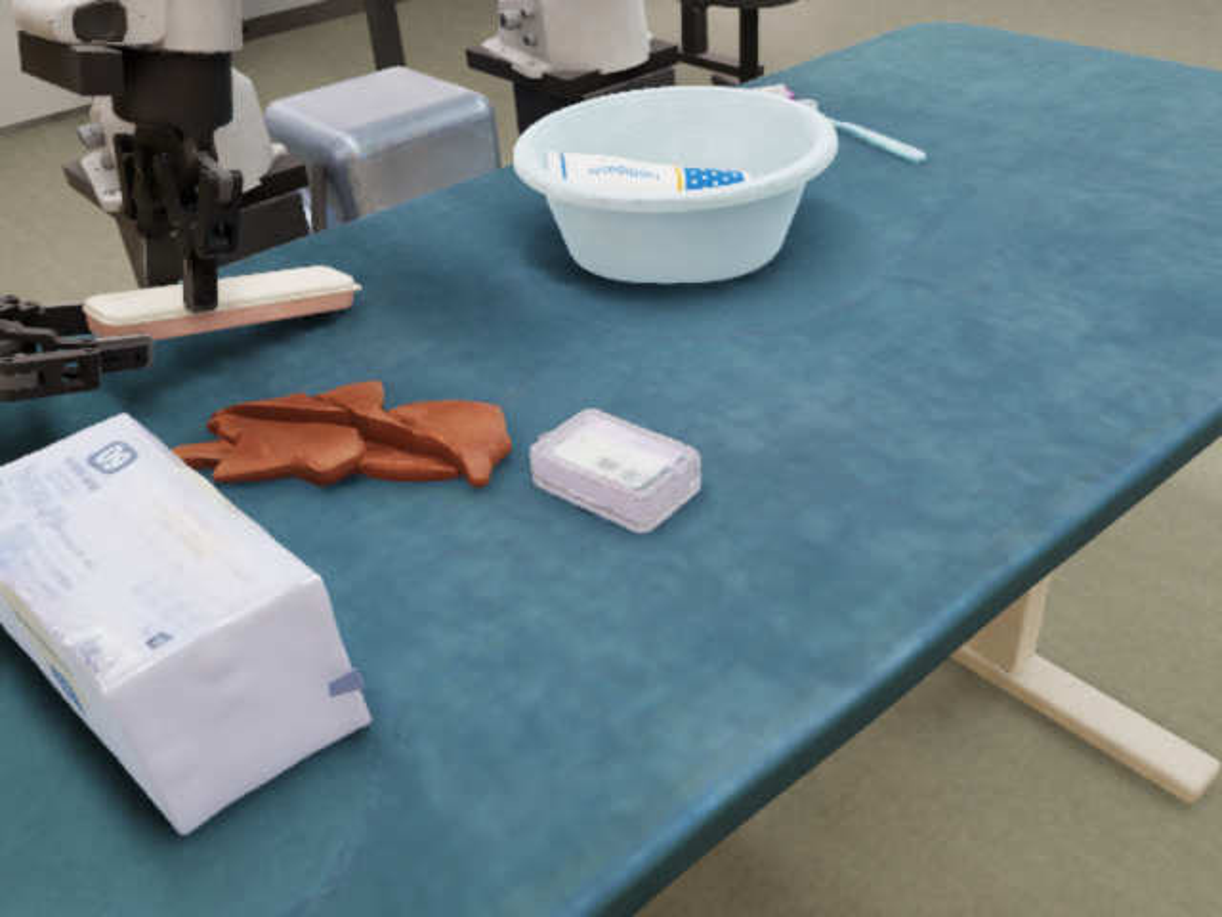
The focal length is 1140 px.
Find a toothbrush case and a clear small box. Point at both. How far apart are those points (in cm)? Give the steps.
Toothbrush case: pixel (228, 319), depth ≈ 81.6 cm
Clear small box: pixel (621, 486), depth ≈ 64.5 cm
Gap across the image ≈ 30.2 cm
Depth gap = 81.6 − 64.5 = 17.1 cm
Total distance = √(gap across the image² + depth gap²) = √(30.2² + 17.1²) = 34.7 cm
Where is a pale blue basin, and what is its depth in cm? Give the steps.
Pixel: (661, 249)
Edge pixels: (526, 184), (805, 184)
Size in pixels = 805 − 526 = 279 px
Physical size ≈ 20.8 cm
Distance from the camera = focal length × physical size / size in pixels = 1140 × 20.8 / 279 = 85.0 cm
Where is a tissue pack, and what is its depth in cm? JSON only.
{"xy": [130, 579], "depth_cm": 50.0}
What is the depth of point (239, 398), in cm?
80.0
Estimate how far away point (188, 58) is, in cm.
71.4
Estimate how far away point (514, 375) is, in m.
0.801
